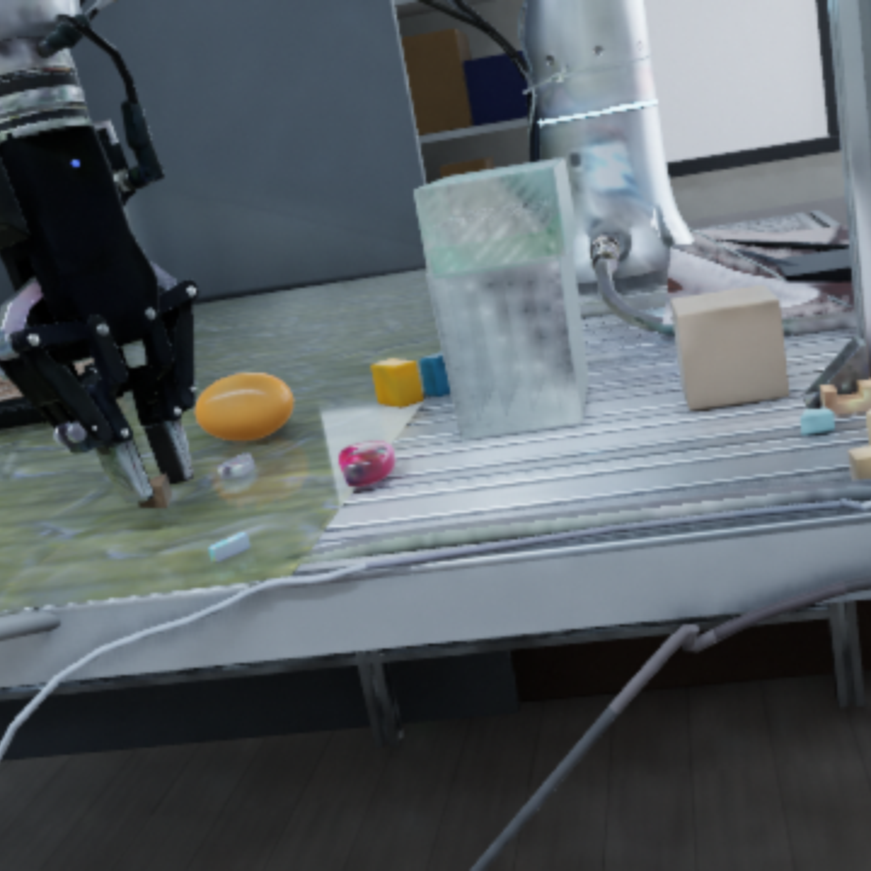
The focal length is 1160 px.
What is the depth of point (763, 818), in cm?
153.9
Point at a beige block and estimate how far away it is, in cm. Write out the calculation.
Location: (741, 335)
Endpoints: (677, 355), (783, 339)
Size in the image = √((783 − 677)² + (355 − 339)²) = 107 px
Actual size ≈ 6.3 cm
Distance = focal length × actual size / size in the image = 1160 × 6.3 / 107 = 68.3 cm
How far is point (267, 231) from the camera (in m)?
1.743
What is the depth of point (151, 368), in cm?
63.8
